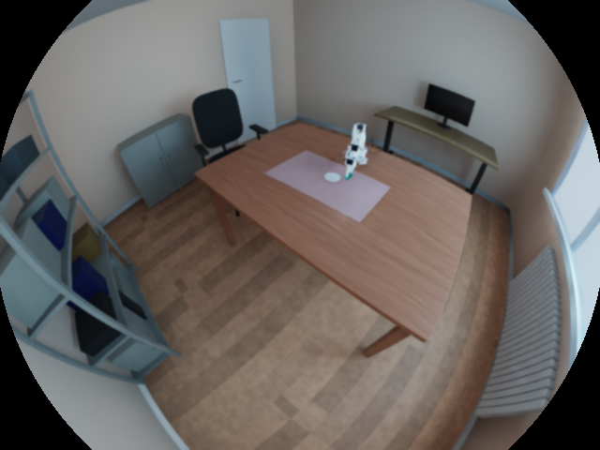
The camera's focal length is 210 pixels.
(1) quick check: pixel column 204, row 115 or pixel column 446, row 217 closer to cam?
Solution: Pixel column 446, row 217.
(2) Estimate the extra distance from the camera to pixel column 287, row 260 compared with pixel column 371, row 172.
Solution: 49.1 cm.
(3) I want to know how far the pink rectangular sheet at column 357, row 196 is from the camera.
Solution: 100.9 cm.
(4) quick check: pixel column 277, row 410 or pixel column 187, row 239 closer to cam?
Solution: Pixel column 277, row 410.
